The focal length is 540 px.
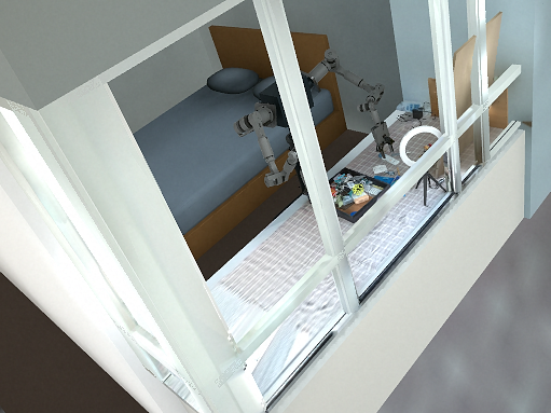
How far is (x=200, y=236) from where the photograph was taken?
4.206m

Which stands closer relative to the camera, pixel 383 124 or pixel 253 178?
pixel 383 124

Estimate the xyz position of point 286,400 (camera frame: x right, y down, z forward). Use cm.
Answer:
(4.5, 81.4, 228.2)

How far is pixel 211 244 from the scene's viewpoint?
4318mm

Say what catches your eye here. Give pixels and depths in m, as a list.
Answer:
- tripod (404,156): 2.807 m

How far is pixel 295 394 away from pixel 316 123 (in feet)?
9.864

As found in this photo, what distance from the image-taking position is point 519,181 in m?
3.440

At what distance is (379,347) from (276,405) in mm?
676

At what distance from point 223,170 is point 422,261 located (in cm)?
198.0

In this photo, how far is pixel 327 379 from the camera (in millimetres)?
2425

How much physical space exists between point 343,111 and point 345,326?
293.6 cm

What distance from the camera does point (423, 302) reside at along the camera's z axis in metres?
2.920

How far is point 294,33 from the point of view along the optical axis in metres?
4.804

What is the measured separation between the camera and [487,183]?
309.9 cm

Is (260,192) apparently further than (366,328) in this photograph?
Yes

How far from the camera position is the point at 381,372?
2791mm

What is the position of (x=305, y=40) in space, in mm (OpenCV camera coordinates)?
(263, -1446, 4740)

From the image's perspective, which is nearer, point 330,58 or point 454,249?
point 454,249
